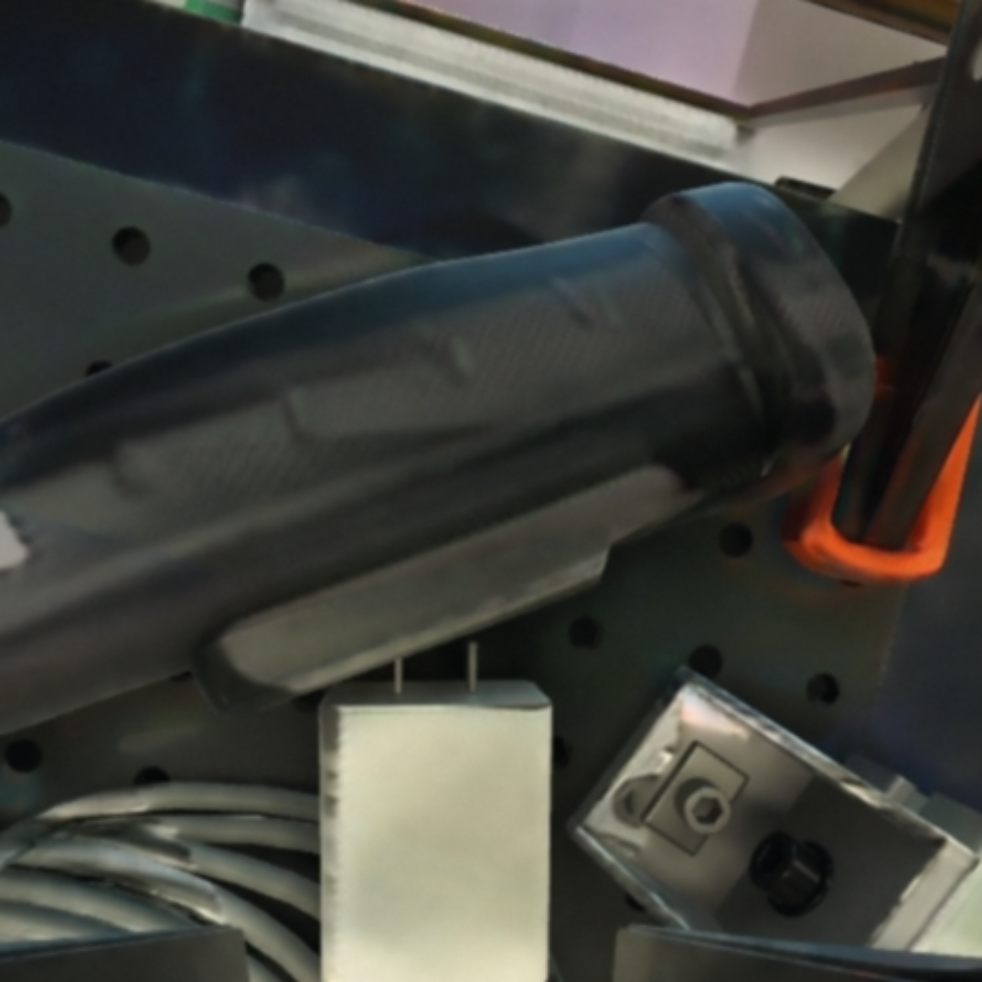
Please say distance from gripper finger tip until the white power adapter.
0.023 m
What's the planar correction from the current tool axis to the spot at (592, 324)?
0.022 m to the right / 0.077 m up
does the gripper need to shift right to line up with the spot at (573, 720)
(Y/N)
Y
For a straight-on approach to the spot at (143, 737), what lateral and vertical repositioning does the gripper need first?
0.058 m to the left / 0.002 m up
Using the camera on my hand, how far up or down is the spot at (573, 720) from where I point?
0.003 m up
